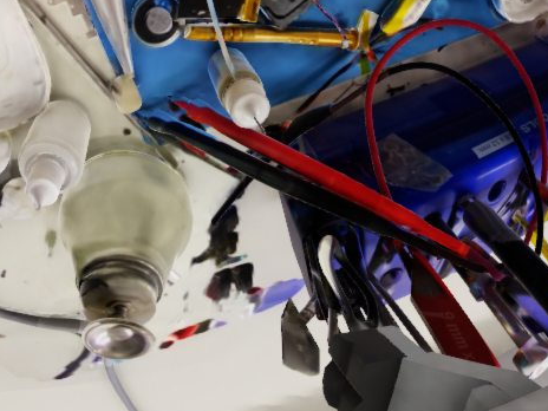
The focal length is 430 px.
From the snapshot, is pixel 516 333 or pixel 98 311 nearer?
pixel 516 333

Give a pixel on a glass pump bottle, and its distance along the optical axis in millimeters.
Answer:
[106,195], 212 millimeters

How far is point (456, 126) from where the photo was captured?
0.22 meters

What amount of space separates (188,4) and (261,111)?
6.5 cm

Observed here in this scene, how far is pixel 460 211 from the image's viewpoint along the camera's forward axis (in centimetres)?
21.9

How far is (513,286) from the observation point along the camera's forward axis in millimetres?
182

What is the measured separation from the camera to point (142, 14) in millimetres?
185

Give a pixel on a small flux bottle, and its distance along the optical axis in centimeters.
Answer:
[223,62], 20.1 centimeters

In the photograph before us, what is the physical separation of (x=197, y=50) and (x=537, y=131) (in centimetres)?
19.5

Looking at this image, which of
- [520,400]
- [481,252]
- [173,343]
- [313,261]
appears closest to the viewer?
[520,400]

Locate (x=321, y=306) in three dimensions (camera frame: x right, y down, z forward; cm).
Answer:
(2.0, 4.0, 16.8)

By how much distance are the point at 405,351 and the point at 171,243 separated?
165 millimetres

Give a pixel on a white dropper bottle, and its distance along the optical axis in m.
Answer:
[51,130], 0.182 m

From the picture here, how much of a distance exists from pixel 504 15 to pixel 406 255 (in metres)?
0.17

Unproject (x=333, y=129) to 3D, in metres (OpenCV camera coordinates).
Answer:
(0.037, -0.045, 0.259)

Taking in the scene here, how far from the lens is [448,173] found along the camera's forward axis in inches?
7.84

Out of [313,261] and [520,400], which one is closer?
[520,400]

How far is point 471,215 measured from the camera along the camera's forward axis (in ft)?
0.65

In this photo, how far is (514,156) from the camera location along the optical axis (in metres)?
0.20

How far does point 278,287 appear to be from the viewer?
35.6 centimetres
